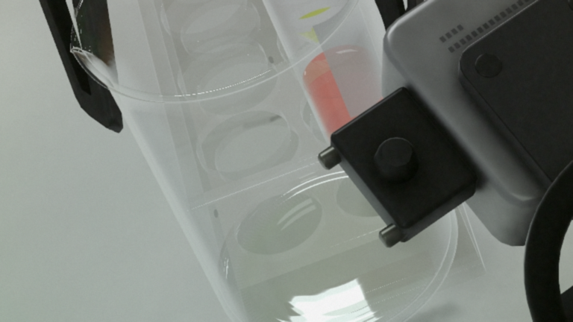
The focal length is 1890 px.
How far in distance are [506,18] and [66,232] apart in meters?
0.40

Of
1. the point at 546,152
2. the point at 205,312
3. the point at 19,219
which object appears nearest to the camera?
the point at 546,152

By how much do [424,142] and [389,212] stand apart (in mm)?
14

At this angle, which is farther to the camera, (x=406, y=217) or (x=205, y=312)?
(x=205, y=312)

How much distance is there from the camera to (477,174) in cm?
32.0

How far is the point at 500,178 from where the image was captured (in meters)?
0.32

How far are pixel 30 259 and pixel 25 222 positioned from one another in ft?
0.07

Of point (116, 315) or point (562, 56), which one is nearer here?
point (562, 56)

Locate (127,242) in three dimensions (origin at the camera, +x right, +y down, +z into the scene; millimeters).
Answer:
(-58, 30, 688)

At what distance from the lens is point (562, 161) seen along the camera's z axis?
0.31 m

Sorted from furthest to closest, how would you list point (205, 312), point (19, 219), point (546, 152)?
point (19, 219) → point (205, 312) → point (546, 152)

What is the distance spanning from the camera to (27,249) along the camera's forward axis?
2.301 ft

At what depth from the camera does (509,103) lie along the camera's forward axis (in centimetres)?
31.5

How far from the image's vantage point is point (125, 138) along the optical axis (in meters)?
0.73

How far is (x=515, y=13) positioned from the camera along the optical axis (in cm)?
32.7

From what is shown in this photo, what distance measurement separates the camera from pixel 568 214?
27.9 centimetres

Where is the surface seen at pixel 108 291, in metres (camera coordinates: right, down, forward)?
(-0.063, 0.046, 0.673)

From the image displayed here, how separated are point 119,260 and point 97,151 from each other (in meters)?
0.06

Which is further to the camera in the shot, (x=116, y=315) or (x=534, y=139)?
(x=116, y=315)

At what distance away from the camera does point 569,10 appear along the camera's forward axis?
321 mm

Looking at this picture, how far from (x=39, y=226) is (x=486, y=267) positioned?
0.18 meters

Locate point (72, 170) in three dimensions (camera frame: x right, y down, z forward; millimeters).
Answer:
(-82, 4, 725)
